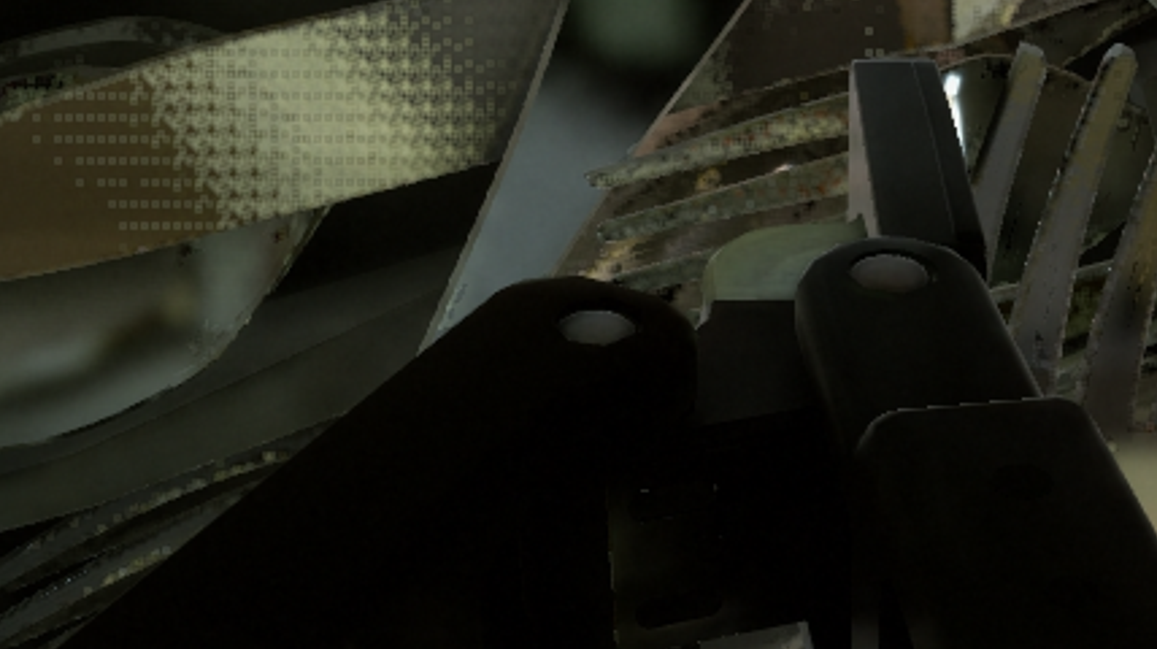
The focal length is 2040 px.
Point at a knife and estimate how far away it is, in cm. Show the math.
Location: (239, 169)
Opposite edges: (206, 40), (252, 224)
Span in the image = √((252 - 206)² + (224 - 40)²) = 190 px
True span ≈ 2.2 cm
Depth = focal length × true span / span in the image = 2040 × 2.2 / 190 = 23.6 cm
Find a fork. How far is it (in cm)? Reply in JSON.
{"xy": [1120, 323], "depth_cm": 17.4}
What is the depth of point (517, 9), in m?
0.220
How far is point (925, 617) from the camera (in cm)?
9.2
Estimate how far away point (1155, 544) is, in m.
0.094
